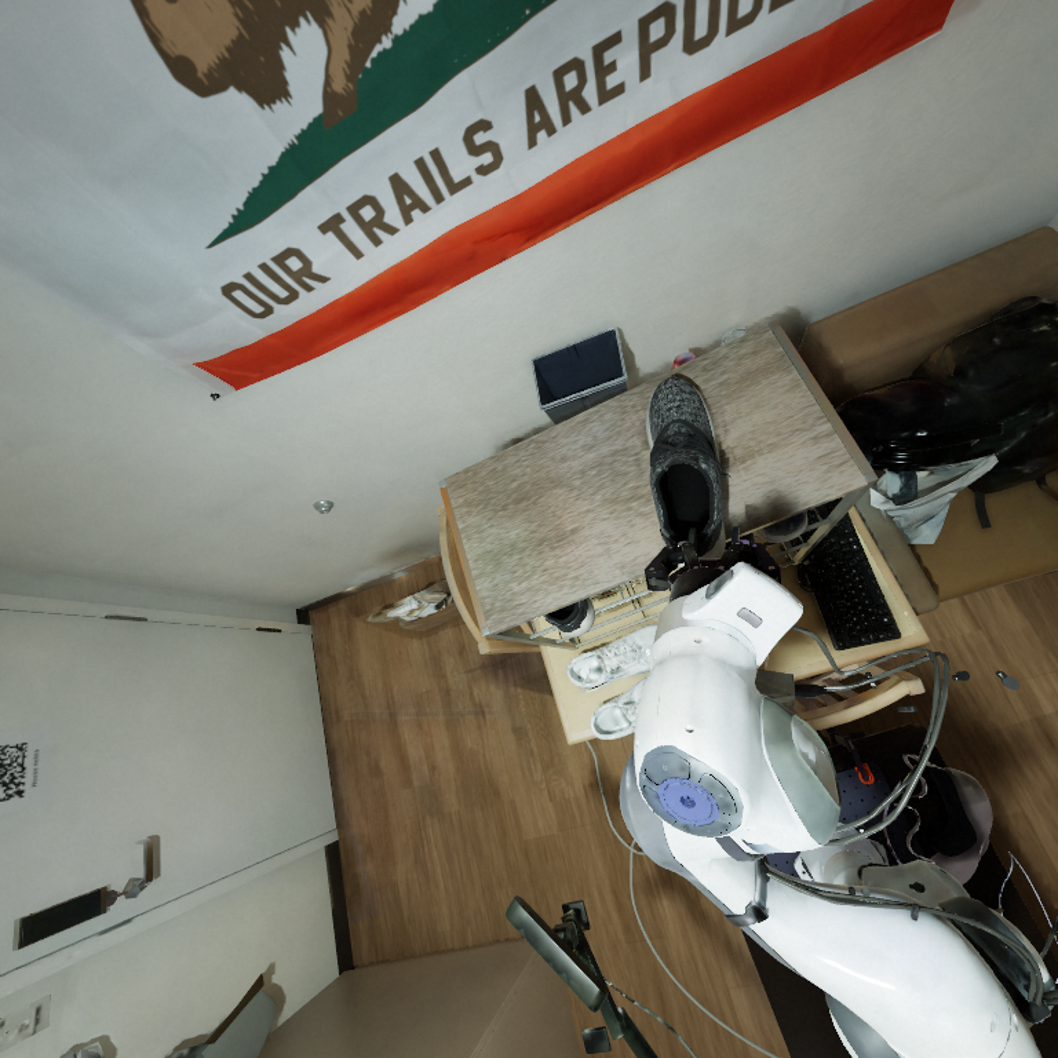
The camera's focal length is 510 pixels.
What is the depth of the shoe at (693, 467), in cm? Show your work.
Physical size ~ 9.8 cm
Endpoints: (650, 470), (721, 466)
Apparent size = sqrt((721 - 650)**2 + (470 - 466)**2) = 71 px
Depth = focal length * physical size / apparent size = 510 * 9.8 / 71 = 70.4 cm
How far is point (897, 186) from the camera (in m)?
1.069
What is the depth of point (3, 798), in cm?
132.6
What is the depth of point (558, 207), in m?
0.893
